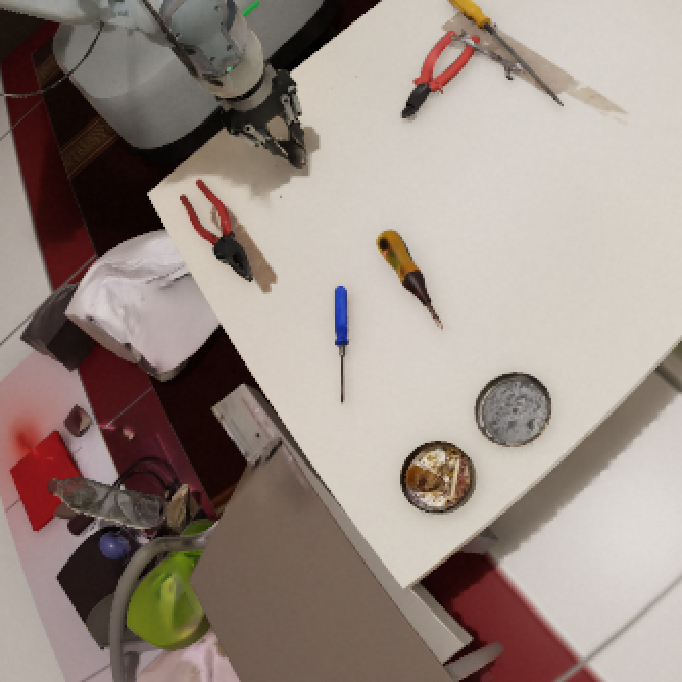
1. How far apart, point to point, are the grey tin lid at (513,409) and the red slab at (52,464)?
roughly 0.977 metres
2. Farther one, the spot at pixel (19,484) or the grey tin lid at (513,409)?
The spot at pixel (19,484) is more distant.
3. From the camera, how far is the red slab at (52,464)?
Roughly 1.197 metres.
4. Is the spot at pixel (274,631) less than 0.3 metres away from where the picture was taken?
nope
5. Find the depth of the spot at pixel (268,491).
It's 0.673 metres away.
